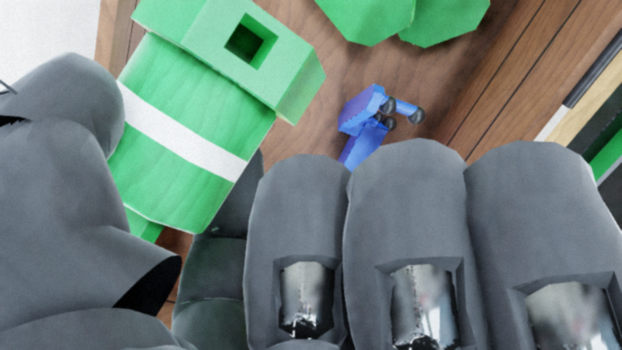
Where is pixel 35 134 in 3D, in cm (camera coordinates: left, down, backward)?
(4.0, -0.6, -7.1)

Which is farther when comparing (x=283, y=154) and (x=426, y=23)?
(x=283, y=154)

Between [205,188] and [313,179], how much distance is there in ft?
0.141

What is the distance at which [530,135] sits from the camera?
17.2 centimetres

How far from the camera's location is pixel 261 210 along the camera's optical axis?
3.02 inches

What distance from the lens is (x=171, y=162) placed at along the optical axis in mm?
107

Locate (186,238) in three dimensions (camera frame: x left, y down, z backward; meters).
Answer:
(0.075, 0.038, -0.294)

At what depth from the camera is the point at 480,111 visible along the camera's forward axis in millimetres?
206

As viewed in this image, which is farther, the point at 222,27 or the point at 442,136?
the point at 442,136

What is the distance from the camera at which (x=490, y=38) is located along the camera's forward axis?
0.213 meters

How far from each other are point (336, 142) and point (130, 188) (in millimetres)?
153

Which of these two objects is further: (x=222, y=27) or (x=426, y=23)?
(x=426, y=23)

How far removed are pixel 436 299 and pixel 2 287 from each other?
0.157 ft

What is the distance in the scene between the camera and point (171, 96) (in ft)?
0.347

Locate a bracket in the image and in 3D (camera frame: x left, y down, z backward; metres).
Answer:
[362, 123], at (-0.024, -0.024, -0.229)

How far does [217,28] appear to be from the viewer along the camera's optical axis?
0.101 metres

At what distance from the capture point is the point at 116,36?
0.515 feet

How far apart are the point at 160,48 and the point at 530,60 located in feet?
0.449
